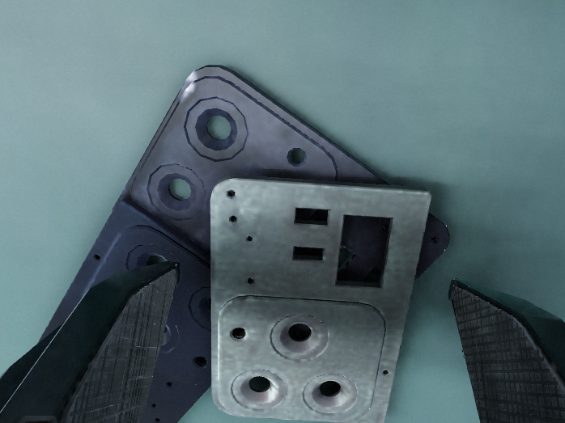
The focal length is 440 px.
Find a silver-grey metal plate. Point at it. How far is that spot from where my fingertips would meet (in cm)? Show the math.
Where the fingertips would meet: at (323, 263), depth ~ 10.4 cm
Silver-grey metal plate: at (368, 362), depth ~ 11.8 cm
Forward = object depth - fingertip depth = 11.8 - 10.4 = 1.4 cm
Right of the fingertips ~ 1.3 cm
Down from the fingertips ~ 2.9 cm
Distance = sqrt(forward**2 + right**2 + down**2) = sqrt(1.4**2 + 1.3**2 + 2.9**2) = 3.5 cm
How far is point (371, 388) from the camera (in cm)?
12.1
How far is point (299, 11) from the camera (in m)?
0.096
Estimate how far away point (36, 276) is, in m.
0.132
